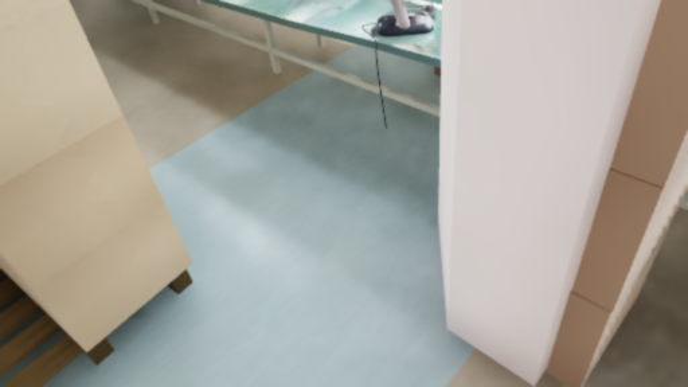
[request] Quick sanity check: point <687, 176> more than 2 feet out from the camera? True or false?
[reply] true
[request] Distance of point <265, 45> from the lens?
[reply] 11.3 feet
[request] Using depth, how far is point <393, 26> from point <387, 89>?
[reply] 2.3 feet
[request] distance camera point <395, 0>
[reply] 6.7 feet
